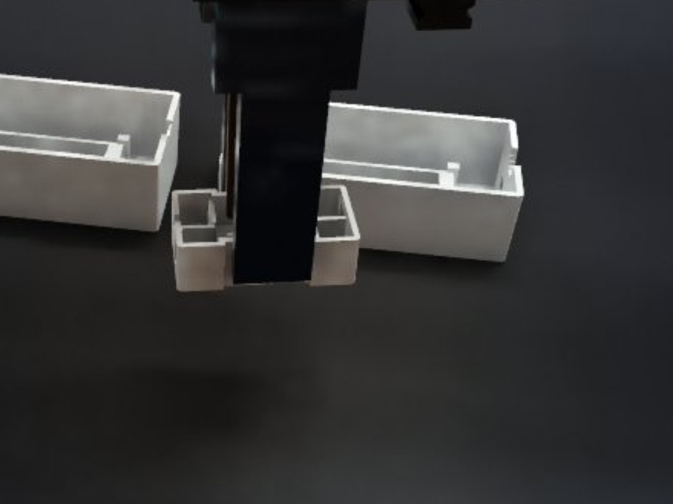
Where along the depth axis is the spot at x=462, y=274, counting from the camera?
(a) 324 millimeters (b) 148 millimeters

a

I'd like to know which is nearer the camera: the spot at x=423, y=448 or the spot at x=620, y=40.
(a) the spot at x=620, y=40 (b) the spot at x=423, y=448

b

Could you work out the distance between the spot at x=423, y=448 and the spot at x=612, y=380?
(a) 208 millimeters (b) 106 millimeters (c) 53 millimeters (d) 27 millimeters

c

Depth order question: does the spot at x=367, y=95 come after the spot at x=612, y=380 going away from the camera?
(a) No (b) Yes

b

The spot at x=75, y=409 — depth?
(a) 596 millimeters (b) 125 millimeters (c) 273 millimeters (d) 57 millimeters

c

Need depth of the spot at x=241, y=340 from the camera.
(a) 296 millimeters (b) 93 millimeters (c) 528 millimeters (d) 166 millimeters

a

